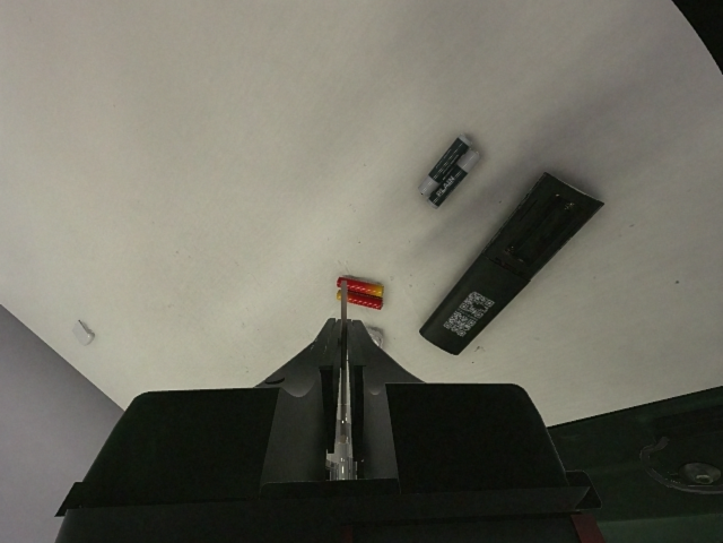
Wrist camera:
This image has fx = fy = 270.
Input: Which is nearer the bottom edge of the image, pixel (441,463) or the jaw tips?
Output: Pixel (441,463) is nearer the bottom of the image than the jaw tips.
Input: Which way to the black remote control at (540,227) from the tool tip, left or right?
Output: Compared with the jaws, the black remote control at (540,227) is off to the right.
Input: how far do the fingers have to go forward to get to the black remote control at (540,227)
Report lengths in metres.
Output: Along where the gripper points, the separation between its tips and the black remote control at (540,227) is 0.061 meters.
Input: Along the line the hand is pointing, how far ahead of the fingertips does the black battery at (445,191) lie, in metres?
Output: Projected onto the approach axis, the distance from the fingertips to the black battery at (445,191) comes to 0.084 meters.
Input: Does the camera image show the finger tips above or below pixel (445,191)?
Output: In the camera image, the finger tips are below pixel (445,191).
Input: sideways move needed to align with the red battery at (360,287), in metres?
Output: Seen from the wrist camera, the red battery at (360,287) is offset from the fingertips by 0.012 meters right.
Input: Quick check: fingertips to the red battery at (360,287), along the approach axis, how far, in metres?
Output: The forward distance from the fingertips along the approach axis to the red battery at (360,287) is 0.072 meters.
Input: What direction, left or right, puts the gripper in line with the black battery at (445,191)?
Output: In this image, the black battery at (445,191) sits on the gripper's right.
